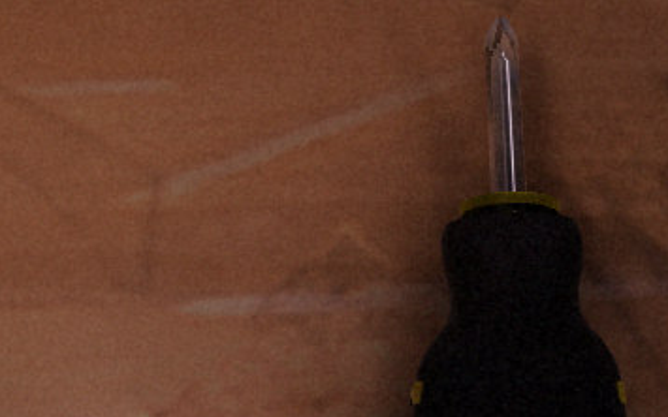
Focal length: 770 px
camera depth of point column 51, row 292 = 0.15 m
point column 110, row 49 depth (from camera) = 0.17 m
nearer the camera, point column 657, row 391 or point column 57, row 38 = point column 657, row 391
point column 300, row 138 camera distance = 0.15 m
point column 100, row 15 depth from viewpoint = 0.17 m
